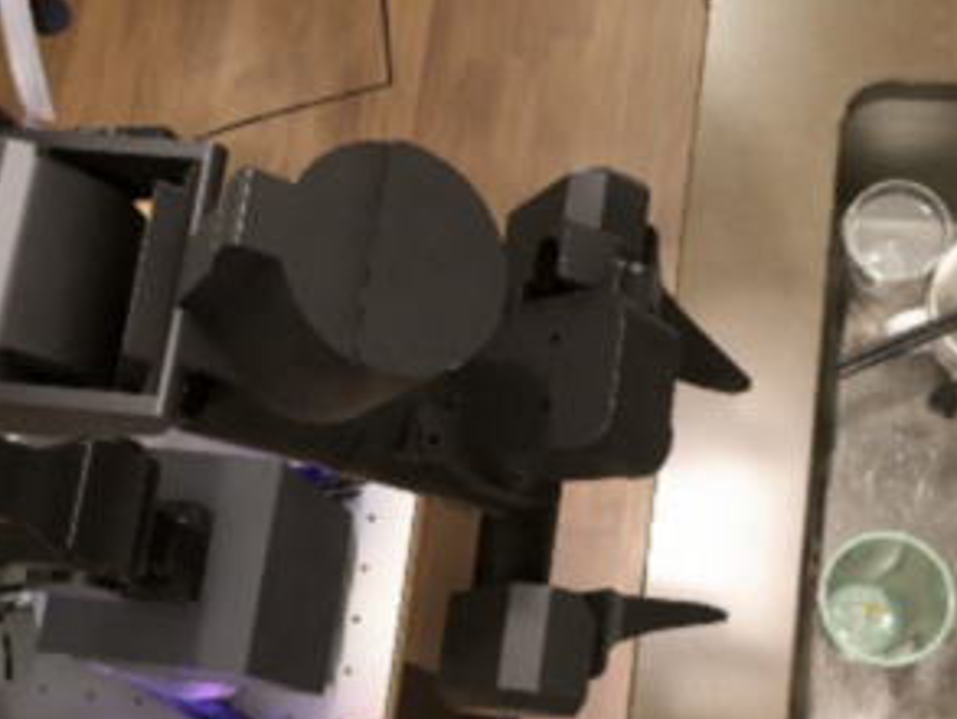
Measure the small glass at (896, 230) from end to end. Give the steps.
Physical span ≈ 8.2 cm
Opposite edges: (854, 274), (933, 194)
Span in the image = √((933 - 854)² + (274 - 194)²) = 112 px
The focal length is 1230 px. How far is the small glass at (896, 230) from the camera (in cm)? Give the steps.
Distance = focal length × physical span / span in the image = 1230 × 8.2 / 112 = 90.1 cm
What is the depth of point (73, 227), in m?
0.32
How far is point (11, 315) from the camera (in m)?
0.31
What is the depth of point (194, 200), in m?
0.32
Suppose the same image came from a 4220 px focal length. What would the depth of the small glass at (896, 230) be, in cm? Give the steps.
Distance = focal length × physical span / span in the image = 4220 × 8.2 / 112 = 309.0 cm
